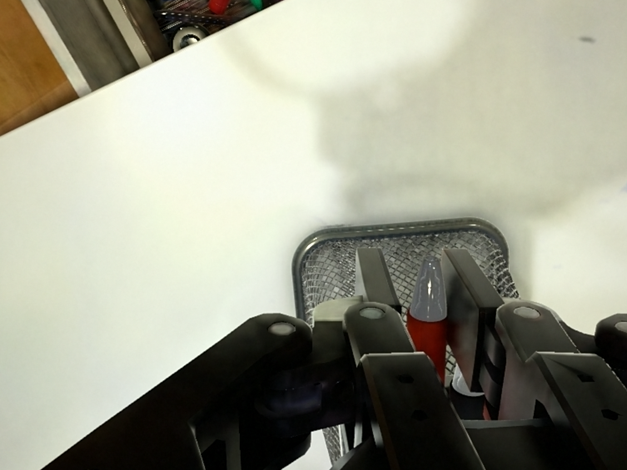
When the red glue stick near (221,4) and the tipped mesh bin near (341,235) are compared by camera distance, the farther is the red glue stick.
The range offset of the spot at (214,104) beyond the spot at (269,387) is 14.0cm.
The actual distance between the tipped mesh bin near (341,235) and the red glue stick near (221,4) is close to 35.9cm.
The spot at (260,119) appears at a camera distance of 25.9cm.
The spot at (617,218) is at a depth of 28.0cm.
